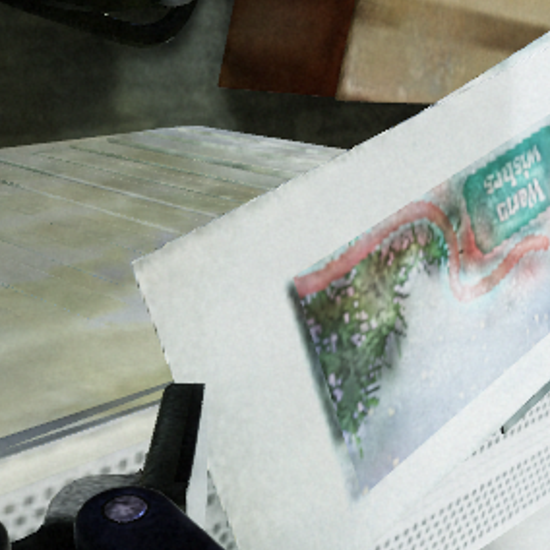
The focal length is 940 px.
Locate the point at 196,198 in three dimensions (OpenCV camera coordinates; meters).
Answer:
(-0.042, -0.041, 0.501)

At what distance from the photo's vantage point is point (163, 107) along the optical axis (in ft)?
2.976

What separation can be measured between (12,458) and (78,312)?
0.358 feet

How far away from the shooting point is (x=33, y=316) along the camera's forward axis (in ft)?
1.053

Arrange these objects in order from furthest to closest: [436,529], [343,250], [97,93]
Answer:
[97,93] → [436,529] → [343,250]

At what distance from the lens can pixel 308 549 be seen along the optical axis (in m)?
0.285

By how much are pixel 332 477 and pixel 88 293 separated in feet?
0.383

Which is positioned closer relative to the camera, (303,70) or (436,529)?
(436,529)

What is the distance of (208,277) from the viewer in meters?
0.255

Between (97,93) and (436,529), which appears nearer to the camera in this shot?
(436,529)

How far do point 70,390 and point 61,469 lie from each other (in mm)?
33

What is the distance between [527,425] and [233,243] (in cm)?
19.6

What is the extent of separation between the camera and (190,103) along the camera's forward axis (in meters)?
0.930

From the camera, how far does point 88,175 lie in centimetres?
55.9

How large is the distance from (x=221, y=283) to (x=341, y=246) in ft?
0.161

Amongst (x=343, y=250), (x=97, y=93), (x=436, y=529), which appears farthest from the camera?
(x=97, y=93)

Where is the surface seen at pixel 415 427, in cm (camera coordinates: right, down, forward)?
(4.7, 5.1, 31.8)

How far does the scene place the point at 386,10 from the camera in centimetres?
86.1

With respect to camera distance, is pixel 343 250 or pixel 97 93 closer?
pixel 343 250

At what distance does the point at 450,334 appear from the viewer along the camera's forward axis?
33.0cm

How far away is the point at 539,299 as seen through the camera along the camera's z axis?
368mm

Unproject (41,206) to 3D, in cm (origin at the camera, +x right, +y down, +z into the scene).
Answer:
(-12.2, -3.6, 48.6)

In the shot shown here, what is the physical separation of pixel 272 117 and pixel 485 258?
69.6cm
